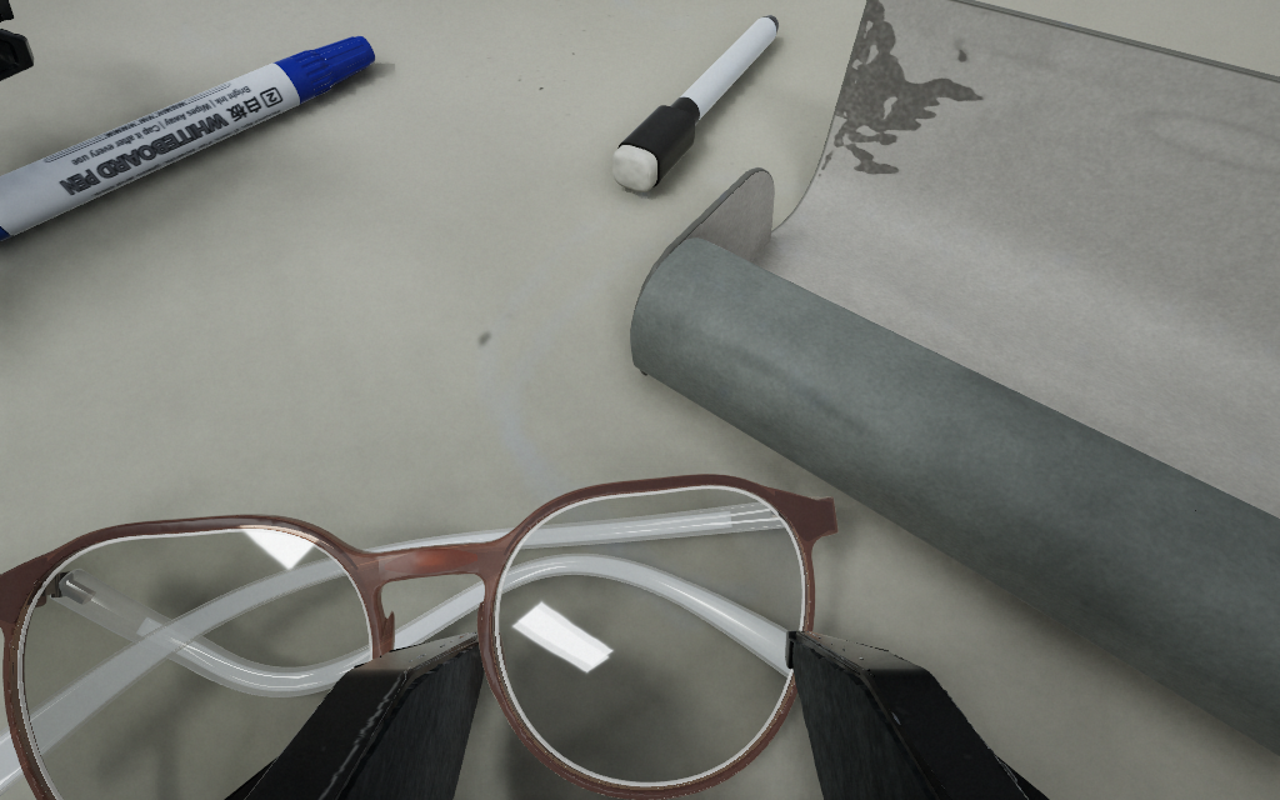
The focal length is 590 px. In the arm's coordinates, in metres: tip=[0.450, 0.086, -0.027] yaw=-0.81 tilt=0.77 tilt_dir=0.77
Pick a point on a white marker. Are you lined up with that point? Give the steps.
White marker: at (128, 161)
Spot straight below the gripper: (638, 658)
Offset right in the picture ≈ -0.149 m
Offset up in the picture ≈ 0.135 m
Picture right, in the arm's axes = (cos(yaw), sin(yaw)) = (cos(-0.81), sin(-0.81)) = (0.689, -0.724)
Picture up, in the arm's axes = (-sin(yaw), cos(yaw)) = (0.724, 0.689)
Move = offset right × picture right + offset up × picture up = -0.149 × (0.689, -0.724) + 0.135 × (0.724, 0.689) = (-0.005, 0.201) m
Target = tip + move = (0.450, 0.086) + (-0.005, 0.201) = (0.445, 0.287) m
Length of the move = √((-0.005)² + 0.201²) = 0.201 m
Lined up (within 0.02 m)? 0.201 ≥ 0.02, so no
